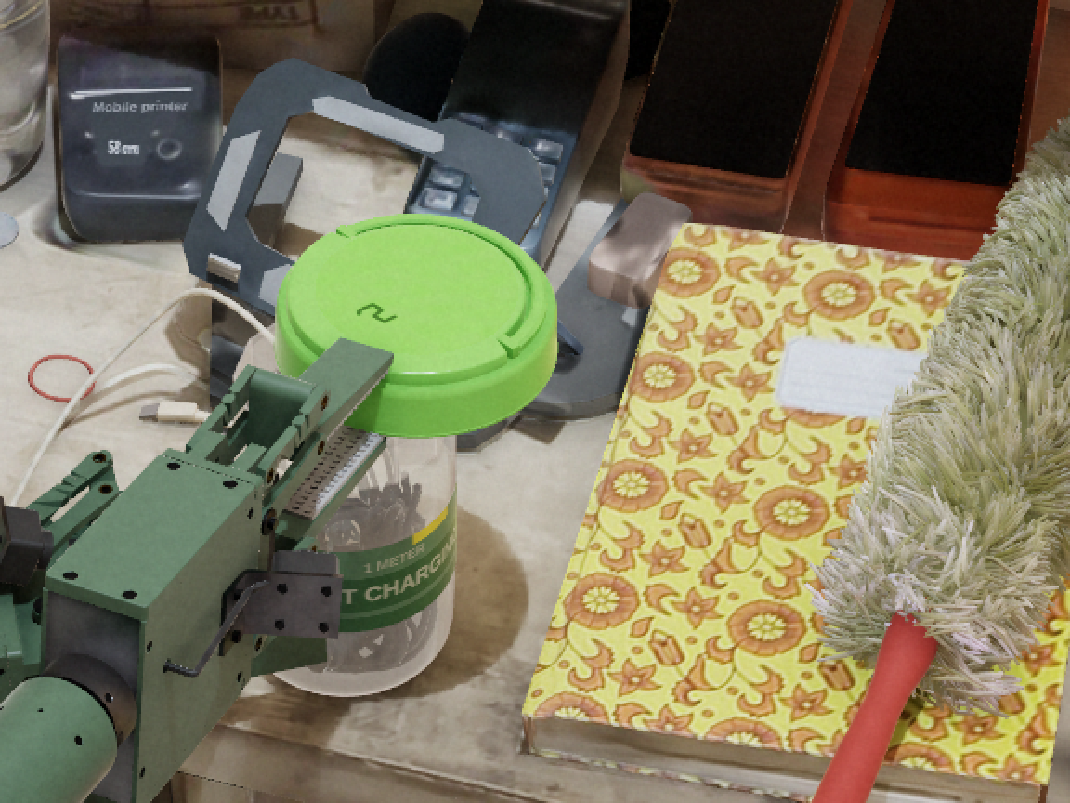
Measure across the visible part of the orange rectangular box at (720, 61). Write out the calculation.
Actual size ≈ 8.3 cm
Edges: (659, 43), (824, 93)
Size in pixels = sqrt((824 - 659)^2 + (93 - 43)^2) = 172 px
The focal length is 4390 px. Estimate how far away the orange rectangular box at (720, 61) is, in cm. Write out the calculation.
Depth = focal length * actual size / size in pixels = 4390 * 8.3 / 172 = 211.8 cm
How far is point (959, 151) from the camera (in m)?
2.068
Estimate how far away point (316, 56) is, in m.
2.177
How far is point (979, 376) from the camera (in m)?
1.865
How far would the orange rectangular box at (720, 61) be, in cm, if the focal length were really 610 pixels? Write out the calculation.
Depth = focal length * actual size / size in pixels = 610 * 8.3 / 172 = 29.4 cm
